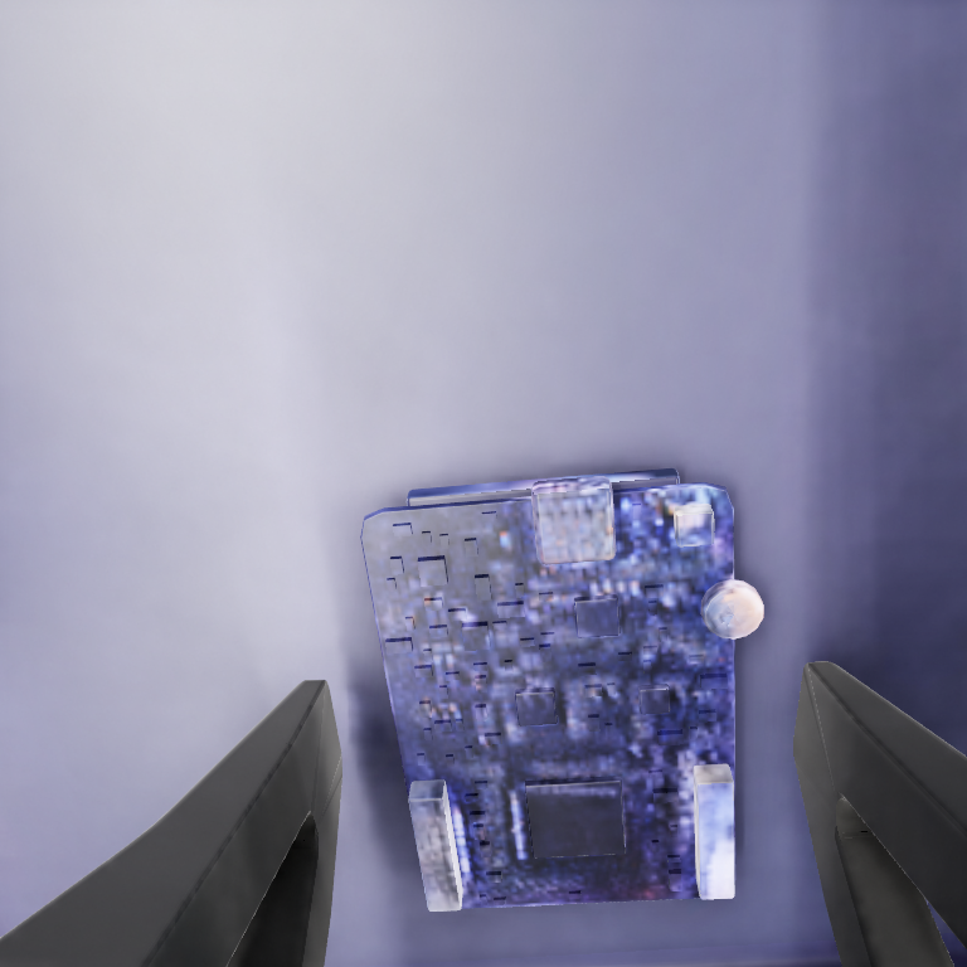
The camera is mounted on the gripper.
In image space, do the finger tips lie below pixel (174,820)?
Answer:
No.
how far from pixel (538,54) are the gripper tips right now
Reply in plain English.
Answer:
Measured at the fingertips, my distance to pixel (538,54) is 0.07m.
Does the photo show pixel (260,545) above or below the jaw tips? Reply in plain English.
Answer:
Pixel (260,545) appears above the jaw tips in the photo.
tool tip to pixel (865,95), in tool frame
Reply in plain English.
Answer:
For the tool tip to get to pixel (865,95), move it 0.03m to the right, 0.06m up and 0.01m forward.
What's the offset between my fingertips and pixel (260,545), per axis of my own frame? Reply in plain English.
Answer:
To land the fingertips on pixel (260,545), translate the gripper 0.04m to the left, 0.02m up and 0.01m forward.
